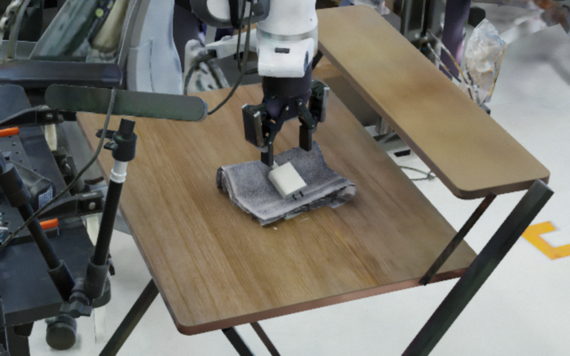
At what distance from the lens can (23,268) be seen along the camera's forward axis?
154.2 centimetres

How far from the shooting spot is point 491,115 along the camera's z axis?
3574 millimetres

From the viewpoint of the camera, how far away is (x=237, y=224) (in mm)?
1770

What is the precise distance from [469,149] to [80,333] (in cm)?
124.1

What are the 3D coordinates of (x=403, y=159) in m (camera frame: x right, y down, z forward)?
(0.331, -0.051, 3.338)

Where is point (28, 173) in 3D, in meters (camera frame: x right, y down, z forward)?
(-0.350, -0.005, 1.633)

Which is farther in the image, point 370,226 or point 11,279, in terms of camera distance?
point 370,226

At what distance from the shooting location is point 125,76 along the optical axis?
2393mm

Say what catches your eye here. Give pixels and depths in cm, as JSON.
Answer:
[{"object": "white charger", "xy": [288, 179], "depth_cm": 180.4}]

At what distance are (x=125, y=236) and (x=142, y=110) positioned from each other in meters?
1.73

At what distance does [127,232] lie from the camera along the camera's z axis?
2.78 metres

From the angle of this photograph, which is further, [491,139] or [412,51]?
[412,51]

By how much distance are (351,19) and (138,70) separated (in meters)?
0.51

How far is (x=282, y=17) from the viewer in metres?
1.66

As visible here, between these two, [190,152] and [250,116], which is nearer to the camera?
[250,116]

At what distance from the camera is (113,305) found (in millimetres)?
2744

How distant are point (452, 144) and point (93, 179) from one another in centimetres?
94.7

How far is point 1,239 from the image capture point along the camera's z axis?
1.57 m
